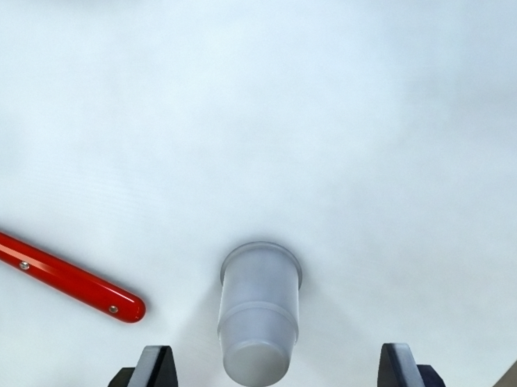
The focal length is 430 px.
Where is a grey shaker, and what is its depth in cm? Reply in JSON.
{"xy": [265, 342], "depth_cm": 18.1}
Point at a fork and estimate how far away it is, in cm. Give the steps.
Pixel: (125, 308)
Edge pixels: (58, 290), (71, 263)
Size in pixels = √((71 - 58)² + (290 - 263)²) = 30 px
Actual size ≈ 1.7 cm
Distance = focal length · actual size / size in pixels = 430 · 1.7 / 30 = 24.4 cm
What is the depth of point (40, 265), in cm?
23.0
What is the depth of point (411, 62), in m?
0.195
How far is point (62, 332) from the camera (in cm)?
26.7
